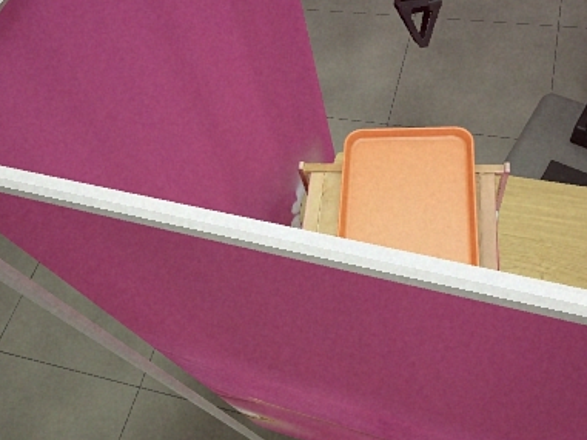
**Question:** If I'm looking through this camera, how far away is the spot at (x=453, y=257)?
**Answer:** 0.92 metres.

**Question:** How far does the camera sit from the spot at (x=402, y=185)?
**Answer:** 1.00 metres.

**Question:** Is it the spot at (x=421, y=226) or the spot at (x=564, y=110) that's closer to the camera?
**Answer:** The spot at (x=421, y=226).

**Question:** What is the depth value of the spot at (x=472, y=105)?
**Answer:** 2.32 metres.

**Question:** How far does the spot at (x=516, y=59) lie from the point of view of this shot?
**Answer:** 2.39 metres.

**Question:** What's the distance to the spot at (x=564, y=45) from the camera position?
**Answer:** 2.38 metres.

**Question:** What's the 3D distance the spot at (x=402, y=185) to the spot at (x=564, y=110)?
**Answer:** 1.30 metres.

**Question:** The spot at (x=453, y=257) from the spot at (x=421, y=226), distance?
**Answer:** 0.07 metres.

